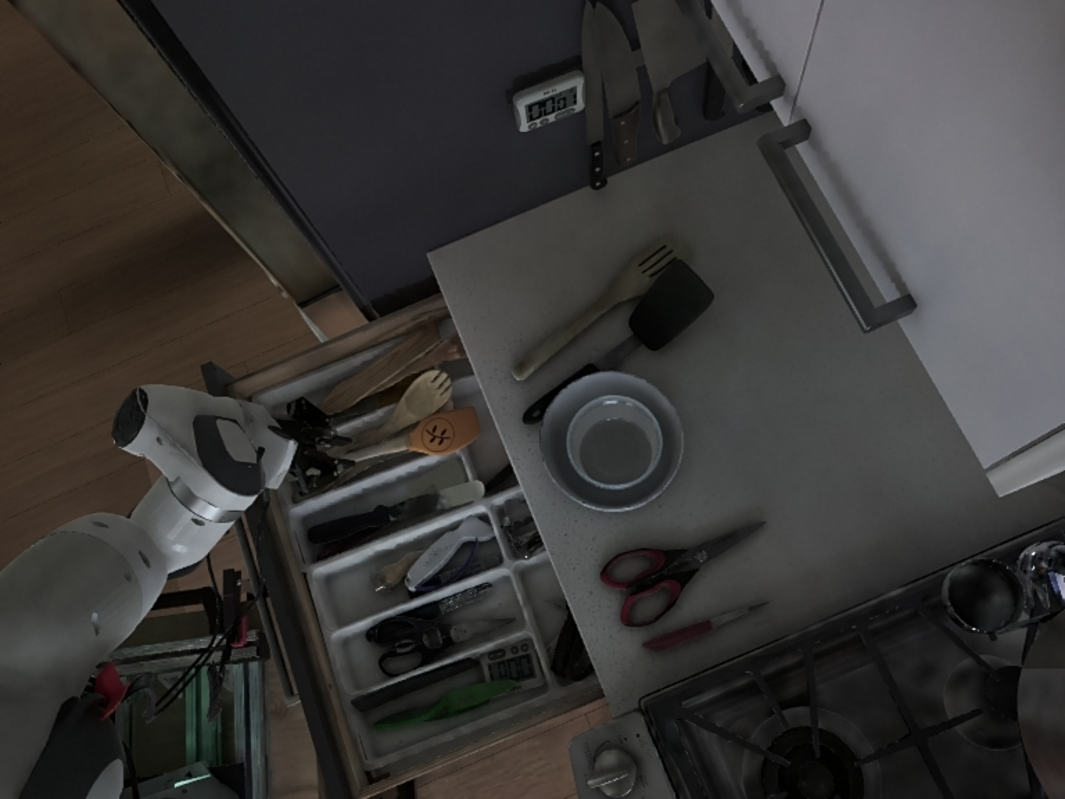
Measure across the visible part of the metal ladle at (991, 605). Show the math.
True size ~ 5.9 cm
Edge pixels: (957, 566), (1012, 630)
Size in pixels = sqrt((1012 - 957)**2 + (630 - 566)**2) = 84 px
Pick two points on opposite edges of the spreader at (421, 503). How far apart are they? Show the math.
True size ~ 27.5 cm
Edge pixels: (308, 536), (483, 486)
Size in pixels = sqrt((483 - 308)**2 + (536 - 486)**2) = 182 px
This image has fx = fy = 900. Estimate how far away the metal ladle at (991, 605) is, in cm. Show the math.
Depth = focal length * true size / size in pixels = 900 * 5.9 / 84 = 63.2 cm
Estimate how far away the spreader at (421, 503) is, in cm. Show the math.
Depth = focal length * true size / size in pixels = 900 * 27.5 / 182 = 136.0 cm
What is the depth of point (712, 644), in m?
1.087
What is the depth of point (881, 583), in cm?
108.4
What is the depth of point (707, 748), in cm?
107.6
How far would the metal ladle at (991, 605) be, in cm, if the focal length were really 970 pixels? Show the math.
Depth = focal length * true size / size in pixels = 970 * 5.9 / 84 = 68.1 cm
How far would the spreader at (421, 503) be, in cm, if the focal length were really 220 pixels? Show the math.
Depth = focal length * true size / size in pixels = 220 * 27.5 / 182 = 33.2 cm
